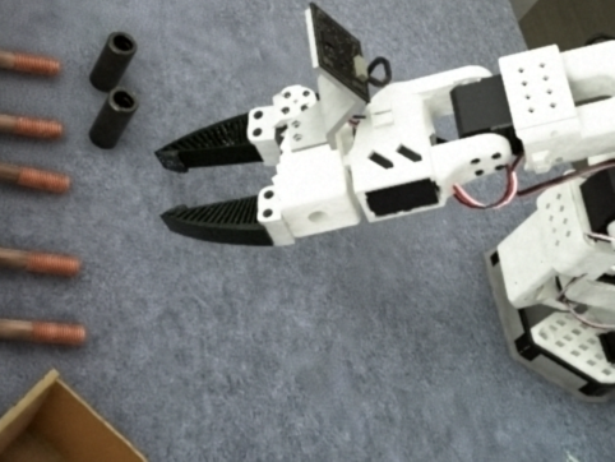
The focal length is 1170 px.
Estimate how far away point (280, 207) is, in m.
0.568
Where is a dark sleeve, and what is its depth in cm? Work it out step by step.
Pixel: (119, 110)
Edges: (99, 111), (127, 126)
Size in the image = √((127 − 99)² + (126 − 111)²) = 32 px
Physical size ≈ 1.8 cm
Distance = focal length × physical size ÷ size in the image = 1170 × 1.8 ÷ 32 = 65.8 cm
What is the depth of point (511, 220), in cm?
76.9
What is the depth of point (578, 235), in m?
0.628
